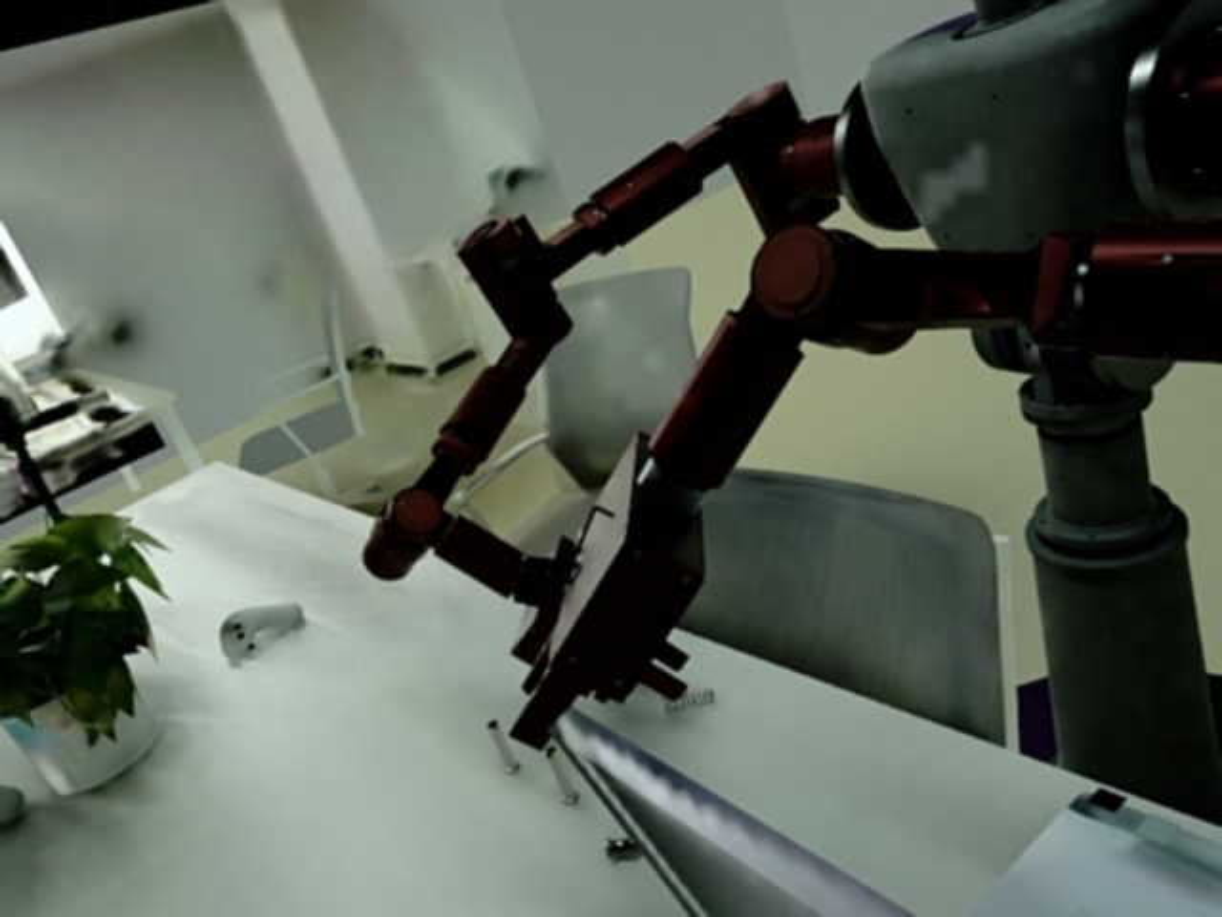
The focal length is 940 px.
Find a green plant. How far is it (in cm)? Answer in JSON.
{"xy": [96, 692], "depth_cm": 108.8}
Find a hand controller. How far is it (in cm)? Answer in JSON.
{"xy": [233, 644], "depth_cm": 136.8}
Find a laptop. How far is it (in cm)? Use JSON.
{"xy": [701, 868], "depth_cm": 29.7}
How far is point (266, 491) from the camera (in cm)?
212.5
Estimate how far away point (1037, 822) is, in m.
0.706
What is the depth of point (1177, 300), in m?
0.373
